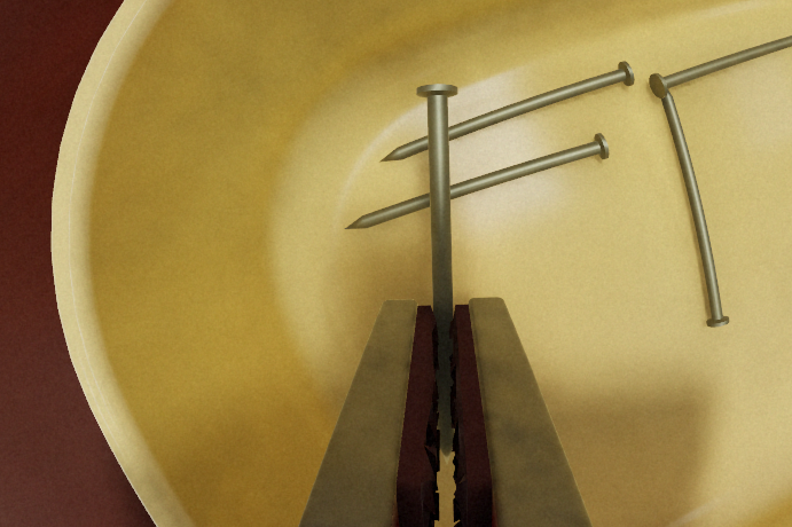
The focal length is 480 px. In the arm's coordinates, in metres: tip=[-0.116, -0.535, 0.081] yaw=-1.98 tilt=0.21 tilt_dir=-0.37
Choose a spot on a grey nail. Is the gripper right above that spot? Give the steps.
Grey nail: at (679, 140)
Spot straight below the gripper: (445, 314)
Error right in the image ≈ 0.055 m
Error up in the image ≈ 0.039 m
Image right, in the arm's axes = (cos(yaw), sin(yaw)) = (cos(-1.98), sin(-1.98)) = (-0.398, -0.917)
Image up, in the arm's axes = (-sin(yaw), cos(yaw)) = (0.917, -0.398)
Move = error right * image right + error up * image up = 0.055 * (-0.398, -0.917) + 0.039 * (0.917, -0.398) = (0.014, -0.066) m
New position = tip + move = (-0.116, -0.535) + (0.014, -0.066) = (-0.102, -0.601) m
Length of the move = sqrt(0.014^2 + (-0.066)^2) = 0.067 m
Lined up (within 0.02 m)? 0.067 >= 0.02, so no
